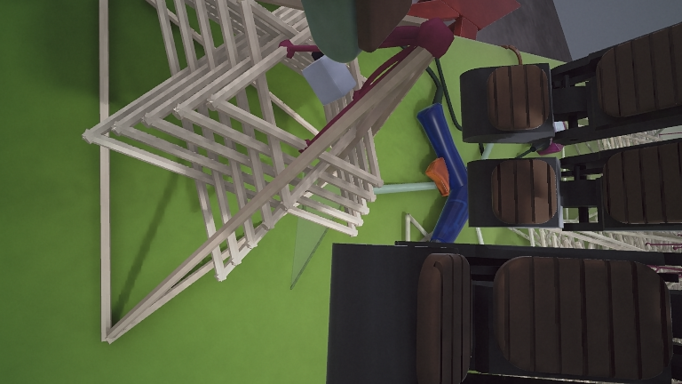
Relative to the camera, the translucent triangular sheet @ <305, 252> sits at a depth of 26.3 cm.
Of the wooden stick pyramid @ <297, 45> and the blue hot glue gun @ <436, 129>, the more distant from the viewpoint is the blue hot glue gun.
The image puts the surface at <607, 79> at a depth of 9.8 cm.
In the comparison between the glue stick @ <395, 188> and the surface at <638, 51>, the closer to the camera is the surface at <638, 51>.
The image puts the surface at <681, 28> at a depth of 8.6 cm.
